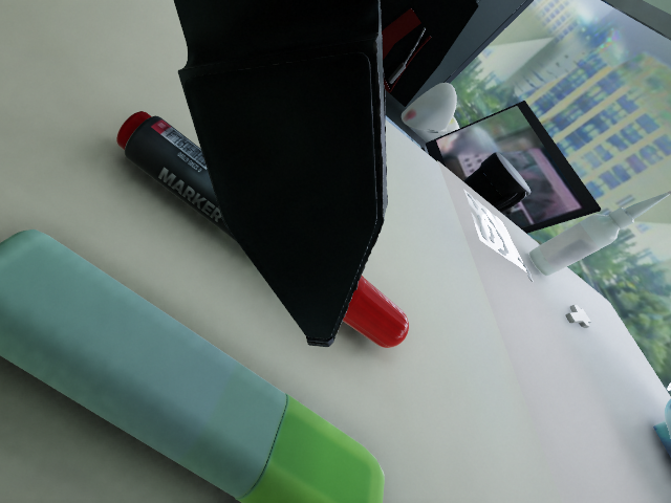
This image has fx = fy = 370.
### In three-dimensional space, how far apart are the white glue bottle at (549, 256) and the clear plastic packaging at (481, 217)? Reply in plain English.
As the crow flies, the white glue bottle at (549, 256) to the clear plastic packaging at (481, 217) is 88 millimetres.

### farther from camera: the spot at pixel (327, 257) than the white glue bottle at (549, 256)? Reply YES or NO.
NO

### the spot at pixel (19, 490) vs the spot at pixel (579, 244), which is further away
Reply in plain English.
In this photo, of the spot at pixel (19, 490) and the spot at pixel (579, 244), the more distant one is the spot at pixel (579, 244).

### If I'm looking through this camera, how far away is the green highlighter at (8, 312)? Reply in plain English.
The z-distance from the camera to the green highlighter at (8, 312) is 67 millimetres.

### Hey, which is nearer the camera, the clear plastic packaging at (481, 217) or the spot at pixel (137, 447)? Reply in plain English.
Of the clear plastic packaging at (481, 217) and the spot at pixel (137, 447), the one in front from the camera's view is the spot at pixel (137, 447).

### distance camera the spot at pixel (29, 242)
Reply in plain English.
The z-distance from the camera to the spot at pixel (29, 242) is 76 millimetres.

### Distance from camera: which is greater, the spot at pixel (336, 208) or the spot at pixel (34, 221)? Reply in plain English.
As for the spot at pixel (336, 208) and the spot at pixel (34, 221), the farther away is the spot at pixel (34, 221).

